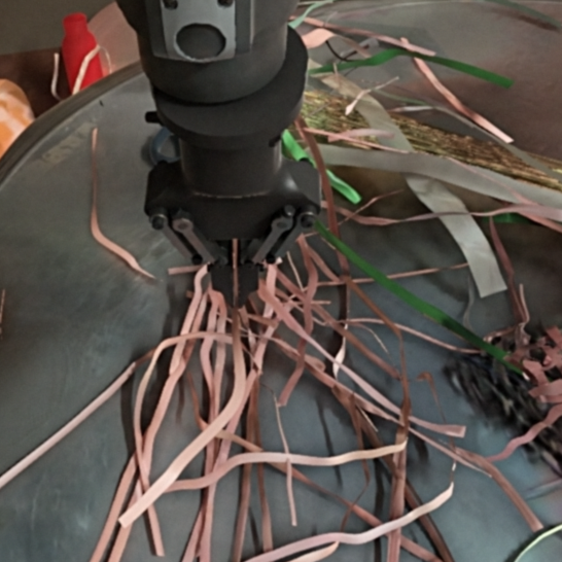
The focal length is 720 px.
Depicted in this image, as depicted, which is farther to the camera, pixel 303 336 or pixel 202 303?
pixel 202 303

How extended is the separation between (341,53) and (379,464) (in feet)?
1.938

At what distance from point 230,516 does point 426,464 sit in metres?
0.131

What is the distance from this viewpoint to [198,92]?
291mm

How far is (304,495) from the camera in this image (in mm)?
450

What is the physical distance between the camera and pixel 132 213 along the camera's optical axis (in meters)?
0.672

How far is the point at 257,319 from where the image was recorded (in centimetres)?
53.8

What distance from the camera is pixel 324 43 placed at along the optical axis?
0.930 m

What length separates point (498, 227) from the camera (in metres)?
0.653

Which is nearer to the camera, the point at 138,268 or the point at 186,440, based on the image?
the point at 186,440

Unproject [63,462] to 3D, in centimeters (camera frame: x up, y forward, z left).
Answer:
(-12.3, 46.3, 14.7)

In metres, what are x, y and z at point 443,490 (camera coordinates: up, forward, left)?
(-0.131, 0.457, -0.100)

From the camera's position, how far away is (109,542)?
421 mm

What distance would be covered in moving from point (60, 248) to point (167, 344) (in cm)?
18.1

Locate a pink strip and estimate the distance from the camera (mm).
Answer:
[136, 508], 355 mm

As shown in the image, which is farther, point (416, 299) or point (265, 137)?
point (416, 299)

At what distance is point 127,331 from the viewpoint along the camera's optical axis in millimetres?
556

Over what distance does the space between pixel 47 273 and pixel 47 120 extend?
0.844 ft
